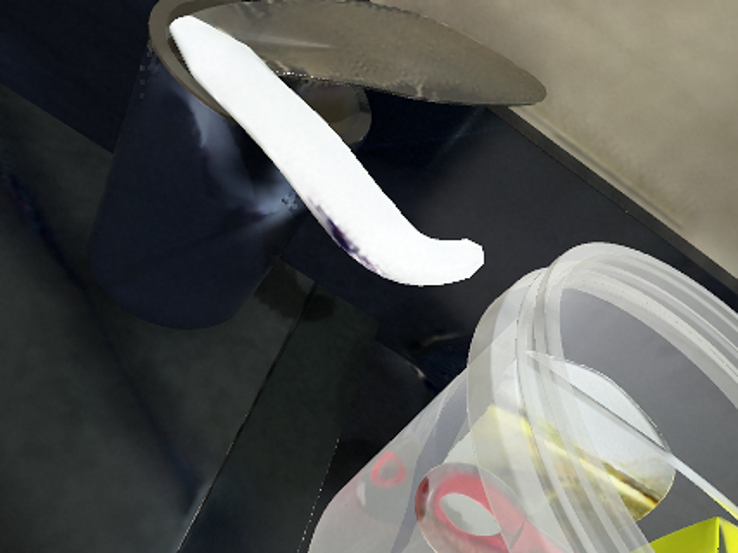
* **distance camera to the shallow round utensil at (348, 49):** 26.1cm
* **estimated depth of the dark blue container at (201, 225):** 26.7cm
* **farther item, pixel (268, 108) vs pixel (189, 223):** pixel (189, 223)
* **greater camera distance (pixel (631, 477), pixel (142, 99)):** pixel (631, 477)
